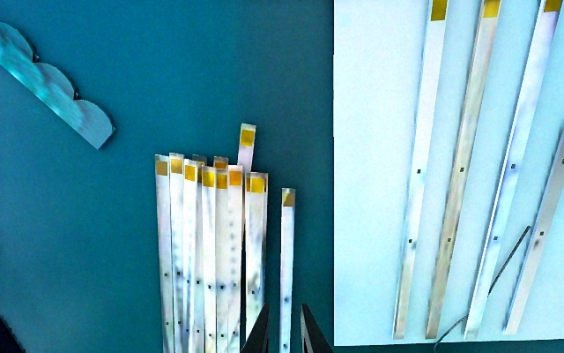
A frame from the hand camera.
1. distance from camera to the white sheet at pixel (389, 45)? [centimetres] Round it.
approx. 10 cm
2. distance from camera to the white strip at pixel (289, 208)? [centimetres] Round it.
approx. 13 cm
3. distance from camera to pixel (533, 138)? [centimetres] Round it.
approx. 12 cm
